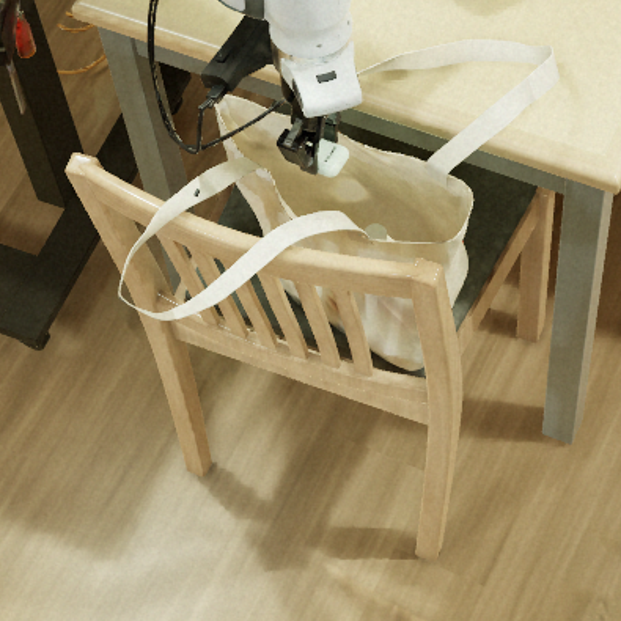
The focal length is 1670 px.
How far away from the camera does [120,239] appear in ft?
6.863

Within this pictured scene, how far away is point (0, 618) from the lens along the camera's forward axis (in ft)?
8.504

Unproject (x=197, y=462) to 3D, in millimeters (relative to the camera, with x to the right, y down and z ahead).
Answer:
(-180, 243, 2654)

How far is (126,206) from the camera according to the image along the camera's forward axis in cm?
193.1

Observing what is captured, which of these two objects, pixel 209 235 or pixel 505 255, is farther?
pixel 505 255

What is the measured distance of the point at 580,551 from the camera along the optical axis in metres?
2.578

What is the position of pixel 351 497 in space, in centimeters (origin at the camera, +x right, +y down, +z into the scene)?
(6.4, 29.6, 265.0)

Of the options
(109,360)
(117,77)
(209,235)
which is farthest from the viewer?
(109,360)

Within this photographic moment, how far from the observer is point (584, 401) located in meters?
2.617

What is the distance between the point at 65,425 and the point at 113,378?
0.115 metres

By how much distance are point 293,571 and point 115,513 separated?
30.5 cm

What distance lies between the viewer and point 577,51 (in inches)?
82.33

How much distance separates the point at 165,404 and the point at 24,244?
1.393 ft

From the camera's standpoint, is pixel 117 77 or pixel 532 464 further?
pixel 532 464

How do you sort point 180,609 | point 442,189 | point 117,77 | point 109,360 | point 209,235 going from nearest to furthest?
point 209,235 < point 442,189 < point 117,77 < point 180,609 < point 109,360

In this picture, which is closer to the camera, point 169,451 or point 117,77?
point 117,77

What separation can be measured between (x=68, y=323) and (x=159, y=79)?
0.627m

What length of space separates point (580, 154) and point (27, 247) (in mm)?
1243

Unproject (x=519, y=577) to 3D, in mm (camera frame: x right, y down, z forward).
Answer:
(318, 407, 2563)

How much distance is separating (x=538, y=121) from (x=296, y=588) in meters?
0.903

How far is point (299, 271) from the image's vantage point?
186.9 centimetres

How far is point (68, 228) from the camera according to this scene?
2.839 m

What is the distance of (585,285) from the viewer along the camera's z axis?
2247 millimetres
